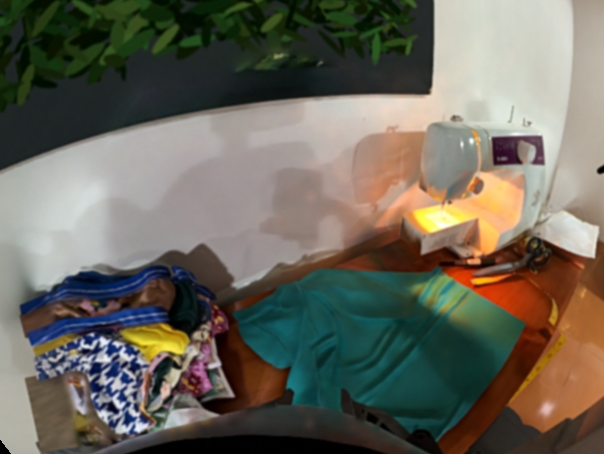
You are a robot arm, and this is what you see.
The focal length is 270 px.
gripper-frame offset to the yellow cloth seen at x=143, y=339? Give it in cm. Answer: It's 20 centimeters to the left, 3 centimeters down and 12 centimeters forward in the gripper's frame.
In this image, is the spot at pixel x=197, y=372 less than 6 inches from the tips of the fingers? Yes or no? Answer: No
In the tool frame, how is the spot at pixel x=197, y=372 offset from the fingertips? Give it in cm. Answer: The TCP reaches the spot at pixel x=197, y=372 after a tool-frame translation of 16 centimeters to the left, 9 centimeters down and 18 centimeters forward.
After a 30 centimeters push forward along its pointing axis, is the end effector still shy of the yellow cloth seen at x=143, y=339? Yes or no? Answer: No
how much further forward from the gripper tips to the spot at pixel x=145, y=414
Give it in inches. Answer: About 4 inches, forward only.
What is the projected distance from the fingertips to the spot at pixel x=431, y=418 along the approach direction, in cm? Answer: 15 centimeters or so.
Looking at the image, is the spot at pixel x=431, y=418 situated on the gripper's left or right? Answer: My answer: right.
